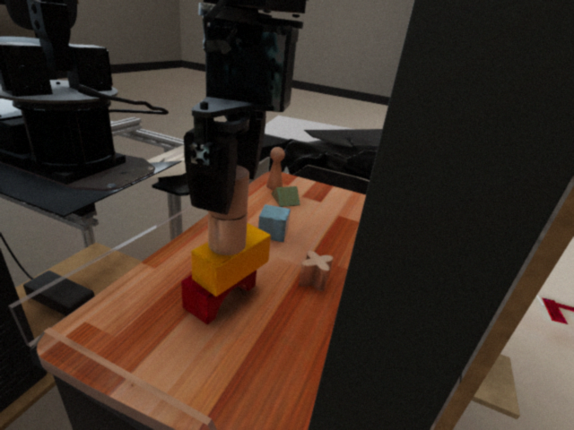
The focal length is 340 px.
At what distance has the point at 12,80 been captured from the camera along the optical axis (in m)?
0.33

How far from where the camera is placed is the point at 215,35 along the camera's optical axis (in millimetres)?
182

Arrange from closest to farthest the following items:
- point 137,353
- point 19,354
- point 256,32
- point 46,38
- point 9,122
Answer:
point 256,32, point 137,353, point 46,38, point 9,122, point 19,354

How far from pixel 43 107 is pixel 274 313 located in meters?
0.31

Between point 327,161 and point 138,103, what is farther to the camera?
point 327,161

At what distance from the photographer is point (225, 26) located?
180 millimetres

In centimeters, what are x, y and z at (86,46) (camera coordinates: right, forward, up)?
(-22.8, 38.7, 19.2)

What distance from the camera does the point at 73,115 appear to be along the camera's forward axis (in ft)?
1.19

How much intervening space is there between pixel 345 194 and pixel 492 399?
701 millimetres

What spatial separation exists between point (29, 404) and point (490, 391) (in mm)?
972

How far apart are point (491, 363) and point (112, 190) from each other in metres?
0.40

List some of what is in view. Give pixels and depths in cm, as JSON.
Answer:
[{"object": "yellow block", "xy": [223, 268], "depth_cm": 24.6}, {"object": "wooden cylinder", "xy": [230, 239], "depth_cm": 24.5}, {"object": "green block", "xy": [280, 194], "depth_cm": 45.3}, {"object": "blue cube", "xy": [272, 215], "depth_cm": 37.0}, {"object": "wooden cross-shaped block", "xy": [321, 265], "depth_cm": 30.8}]

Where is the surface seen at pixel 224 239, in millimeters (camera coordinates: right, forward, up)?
(-45, 244, -18)

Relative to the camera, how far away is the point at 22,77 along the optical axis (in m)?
0.34

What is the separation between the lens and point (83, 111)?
14.39 inches

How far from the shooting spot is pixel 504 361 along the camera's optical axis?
36.31 inches

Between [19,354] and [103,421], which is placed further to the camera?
[19,354]

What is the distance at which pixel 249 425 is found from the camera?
20.4 centimetres
